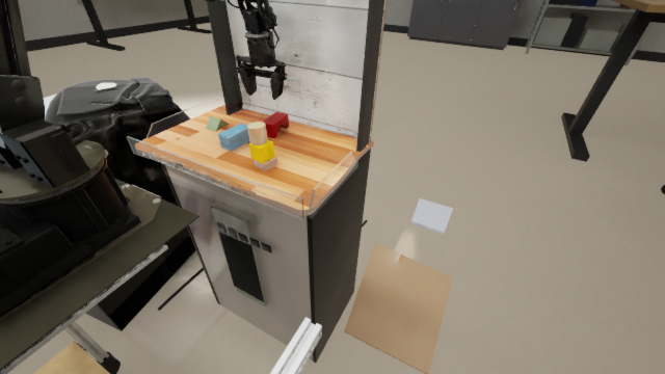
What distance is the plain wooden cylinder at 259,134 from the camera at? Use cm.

46.3 cm

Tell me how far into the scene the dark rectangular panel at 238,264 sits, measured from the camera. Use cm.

62.1 cm

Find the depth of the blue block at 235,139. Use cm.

54.0 cm

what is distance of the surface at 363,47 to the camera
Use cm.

48.8 cm

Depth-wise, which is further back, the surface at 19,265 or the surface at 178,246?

the surface at 178,246

